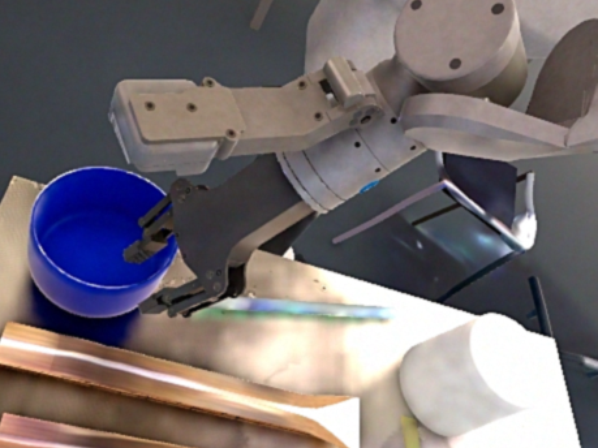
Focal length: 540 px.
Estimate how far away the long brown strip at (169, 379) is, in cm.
45.8
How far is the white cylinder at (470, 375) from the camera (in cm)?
51.4
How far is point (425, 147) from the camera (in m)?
0.305
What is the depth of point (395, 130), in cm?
29.2
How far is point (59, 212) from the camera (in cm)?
47.6
